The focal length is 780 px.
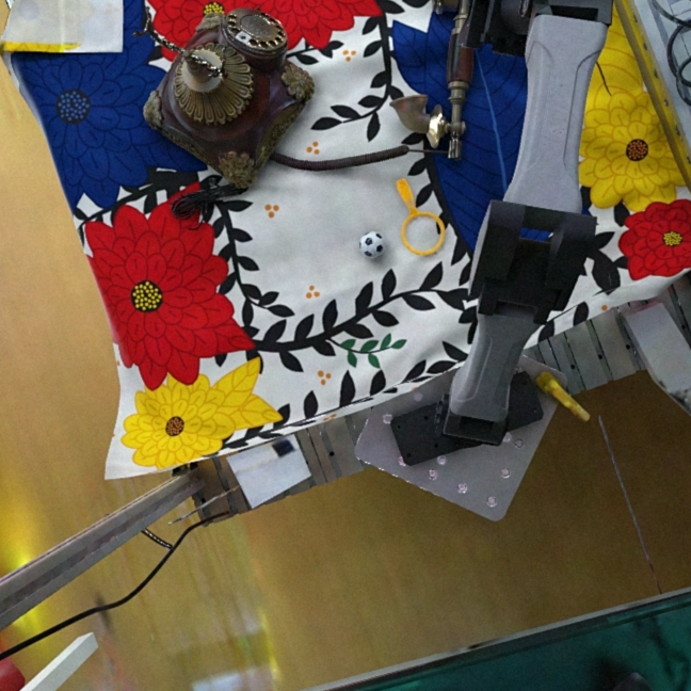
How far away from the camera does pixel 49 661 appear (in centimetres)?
195.2

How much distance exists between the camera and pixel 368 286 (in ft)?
3.604

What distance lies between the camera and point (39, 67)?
3.726ft

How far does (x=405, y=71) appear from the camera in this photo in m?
1.084

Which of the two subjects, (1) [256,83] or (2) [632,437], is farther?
(2) [632,437]

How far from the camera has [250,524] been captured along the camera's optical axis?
6.219 ft

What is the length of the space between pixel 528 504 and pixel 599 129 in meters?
1.026

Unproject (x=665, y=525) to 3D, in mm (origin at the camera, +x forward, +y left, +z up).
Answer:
(1803, -742, -416)

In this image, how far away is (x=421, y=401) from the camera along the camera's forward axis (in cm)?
108.5

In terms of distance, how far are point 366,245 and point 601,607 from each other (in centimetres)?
120.5

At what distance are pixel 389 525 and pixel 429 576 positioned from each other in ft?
0.499

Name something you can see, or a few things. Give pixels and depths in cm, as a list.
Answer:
- yellow orange ring (404, 193): 108.9 cm
- long grey block (688, 389): 104.1 cm
- rotary phone (232, 108): 100.2 cm
- black bundled cable (196, 202): 110.8 cm
- yellow clip (548, 379): 105.7 cm

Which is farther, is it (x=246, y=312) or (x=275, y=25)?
(x=246, y=312)

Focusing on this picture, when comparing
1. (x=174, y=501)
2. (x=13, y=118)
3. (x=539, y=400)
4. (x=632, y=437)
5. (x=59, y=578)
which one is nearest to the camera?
(x=59, y=578)

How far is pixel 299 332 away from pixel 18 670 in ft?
4.572

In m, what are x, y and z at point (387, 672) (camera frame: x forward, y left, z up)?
(1.161, -0.062, -0.483)

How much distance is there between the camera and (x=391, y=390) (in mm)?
1047

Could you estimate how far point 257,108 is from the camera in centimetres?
102.7
